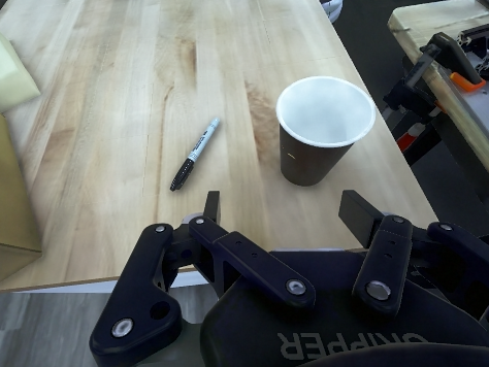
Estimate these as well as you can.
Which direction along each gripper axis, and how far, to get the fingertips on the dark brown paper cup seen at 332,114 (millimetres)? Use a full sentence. Using the gripper's own axes, the move from the fingertips to the dark brown paper cup seen at 332,114 is 79 mm right, 47 mm up and 112 mm forward.
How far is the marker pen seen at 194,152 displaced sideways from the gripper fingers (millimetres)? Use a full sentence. Seen from the wrist camera, the marker pen seen at 194,152 is offset from the fingertips by 91 mm left.
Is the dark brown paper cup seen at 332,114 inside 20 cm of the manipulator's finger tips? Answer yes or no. Yes
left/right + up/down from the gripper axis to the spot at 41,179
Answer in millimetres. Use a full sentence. Aligning the claw with the spot at 41,179 in the tool frame takes 325 mm left and 52 mm down.
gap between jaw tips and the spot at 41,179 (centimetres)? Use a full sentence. From the fingertips, the distance to the spot at 41,179 comes to 36.3 cm.
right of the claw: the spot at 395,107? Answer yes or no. Yes
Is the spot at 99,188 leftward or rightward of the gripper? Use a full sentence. With the gripper as reference, the spot at 99,188 sits to the left.
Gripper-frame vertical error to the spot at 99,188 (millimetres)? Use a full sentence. The up/down offset of the spot at 99,188 from the tool axis, in gripper coordinates, is 57 mm down.
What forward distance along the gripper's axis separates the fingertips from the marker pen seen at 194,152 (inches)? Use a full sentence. Along the tool axis, the marker pen seen at 194,152 sits beyond the tool tip by 6.1 in.
